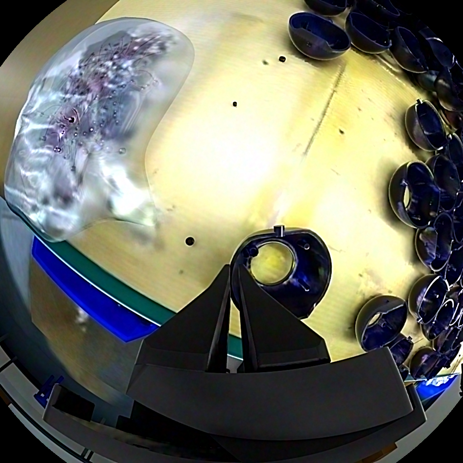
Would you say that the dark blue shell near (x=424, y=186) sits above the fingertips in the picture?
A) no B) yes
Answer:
B
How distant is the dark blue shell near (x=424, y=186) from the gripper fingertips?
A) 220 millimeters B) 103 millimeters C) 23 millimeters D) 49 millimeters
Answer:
A
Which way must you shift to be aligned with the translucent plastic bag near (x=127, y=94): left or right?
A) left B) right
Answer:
A
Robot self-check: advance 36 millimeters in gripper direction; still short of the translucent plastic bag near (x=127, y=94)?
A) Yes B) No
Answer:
A
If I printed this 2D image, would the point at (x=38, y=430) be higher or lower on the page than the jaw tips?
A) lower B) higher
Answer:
A
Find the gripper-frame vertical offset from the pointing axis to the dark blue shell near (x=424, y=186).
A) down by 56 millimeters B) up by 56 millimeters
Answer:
B
